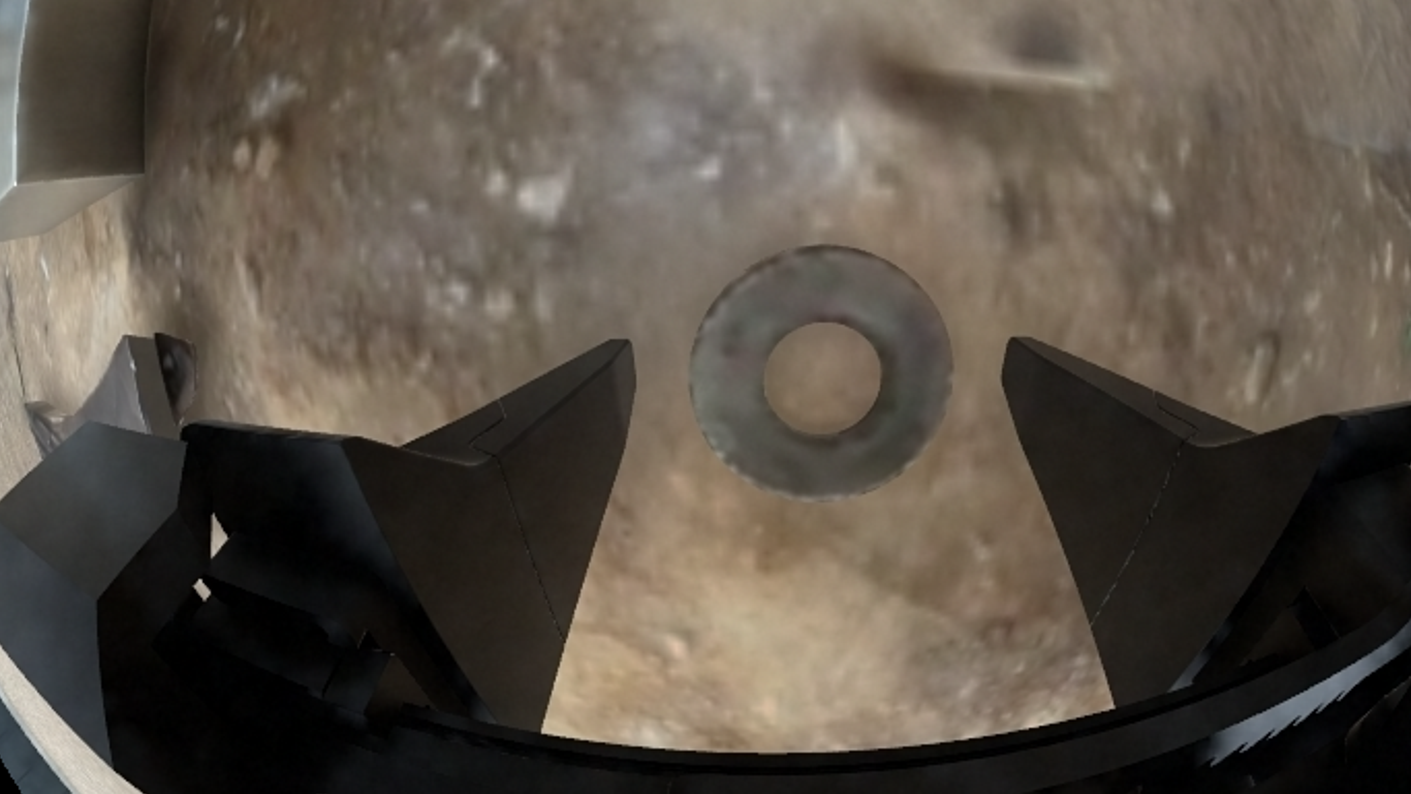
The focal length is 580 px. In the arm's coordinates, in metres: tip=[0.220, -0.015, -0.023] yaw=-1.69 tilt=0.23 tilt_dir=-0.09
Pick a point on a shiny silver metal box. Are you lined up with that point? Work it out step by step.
Shiny silver metal box: at (116, 127)
Where the gripper would land: (820, 351)
Gap right in the picture ≈ -0.225 m
Gap up in the picture ≈ 0.079 m
Picture right, in the arm's axes = (cos(yaw), sin(yaw)) = (cos(-1.69), sin(-1.69)) = (-0.119, -0.993)
Picture up, in the arm's axes = (-sin(yaw), cos(yaw)) = (0.993, -0.119)
Move = gap right * picture right + gap up * picture up = -0.225 * (-0.119, -0.993) + 0.079 * (0.993, -0.119) = (0.105, 0.214) m
Goal = tip + move = (0.220, -0.015) + (0.105, 0.214) = (0.325, 0.199) m
Length of the move = sqrt(0.105^2 + 0.214^2) = 0.238 m
Lined up (within 0.02 m)? 0.238 >= 0.02, so no
